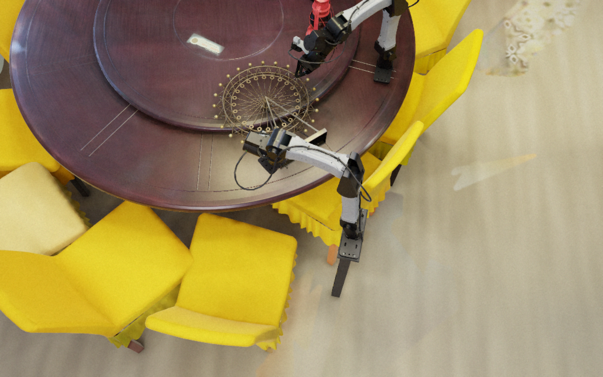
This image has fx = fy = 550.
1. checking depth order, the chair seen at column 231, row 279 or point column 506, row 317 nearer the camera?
chair seen at column 231, row 279
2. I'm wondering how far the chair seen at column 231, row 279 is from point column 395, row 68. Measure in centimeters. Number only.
113
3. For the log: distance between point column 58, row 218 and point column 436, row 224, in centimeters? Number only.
182
